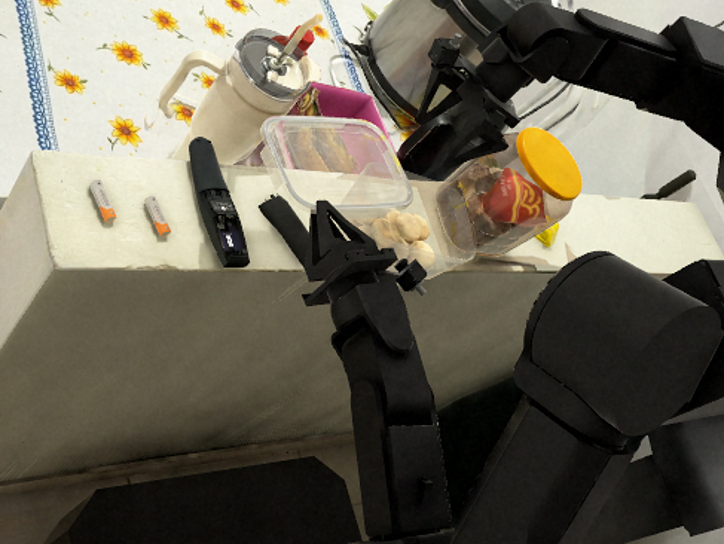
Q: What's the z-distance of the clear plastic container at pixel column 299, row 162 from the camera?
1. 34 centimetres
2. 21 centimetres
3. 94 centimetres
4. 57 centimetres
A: 3. 94 centimetres
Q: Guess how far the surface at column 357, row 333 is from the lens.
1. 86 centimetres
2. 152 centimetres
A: 1. 86 centimetres
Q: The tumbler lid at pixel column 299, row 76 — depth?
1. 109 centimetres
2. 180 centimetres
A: 1. 109 centimetres
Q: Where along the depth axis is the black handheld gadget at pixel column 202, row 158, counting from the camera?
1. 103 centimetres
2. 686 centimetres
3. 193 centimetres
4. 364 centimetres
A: 1. 103 centimetres
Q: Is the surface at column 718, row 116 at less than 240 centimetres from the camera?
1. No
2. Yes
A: 2. Yes
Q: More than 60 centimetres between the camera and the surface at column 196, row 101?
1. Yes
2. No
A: 1. Yes
